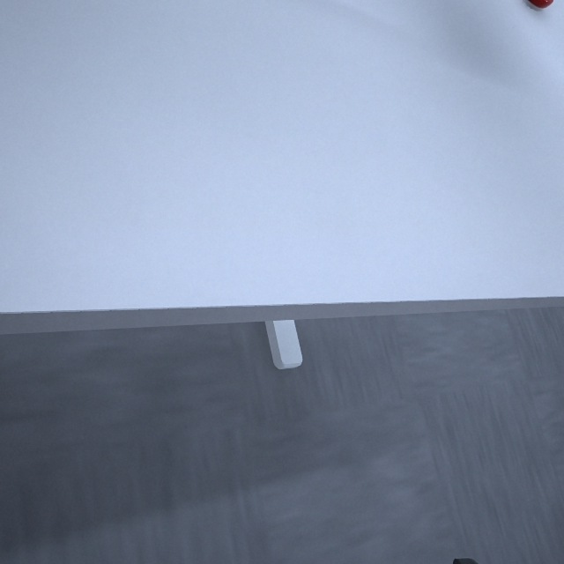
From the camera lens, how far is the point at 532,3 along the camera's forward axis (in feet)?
1.912

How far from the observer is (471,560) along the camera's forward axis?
0.313ft

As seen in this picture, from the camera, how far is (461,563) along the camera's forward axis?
9.5cm
